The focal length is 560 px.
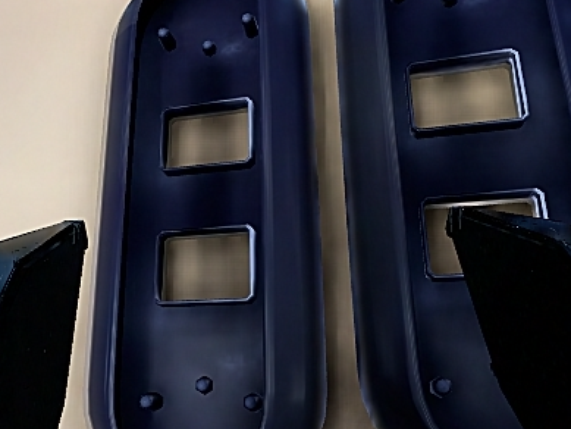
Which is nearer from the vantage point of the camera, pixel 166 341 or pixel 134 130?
pixel 166 341

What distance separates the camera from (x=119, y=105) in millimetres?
152

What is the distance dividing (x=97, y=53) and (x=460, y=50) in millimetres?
112

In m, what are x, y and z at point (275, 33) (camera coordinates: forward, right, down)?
(0.151, -0.003, -0.048)

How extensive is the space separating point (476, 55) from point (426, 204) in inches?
1.62

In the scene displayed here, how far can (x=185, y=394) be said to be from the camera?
138 millimetres

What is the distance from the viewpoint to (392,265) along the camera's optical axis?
127 mm

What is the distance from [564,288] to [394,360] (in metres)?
0.053

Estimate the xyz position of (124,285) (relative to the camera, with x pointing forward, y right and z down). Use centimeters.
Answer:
(14.9, -4.4, 2.0)

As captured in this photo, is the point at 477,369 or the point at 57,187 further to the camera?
the point at 57,187

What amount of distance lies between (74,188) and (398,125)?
0.097m

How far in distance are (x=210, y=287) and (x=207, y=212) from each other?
21mm

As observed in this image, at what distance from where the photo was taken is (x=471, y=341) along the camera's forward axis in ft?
0.437

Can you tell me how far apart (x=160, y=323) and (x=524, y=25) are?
123 millimetres

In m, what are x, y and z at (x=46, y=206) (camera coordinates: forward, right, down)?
(0.166, -0.074, -0.003)

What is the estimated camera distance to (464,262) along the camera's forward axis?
0.332ft

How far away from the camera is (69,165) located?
6.68 inches

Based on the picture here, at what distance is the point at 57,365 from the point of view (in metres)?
0.080

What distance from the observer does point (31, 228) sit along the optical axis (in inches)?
6.48

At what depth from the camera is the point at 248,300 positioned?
139 millimetres
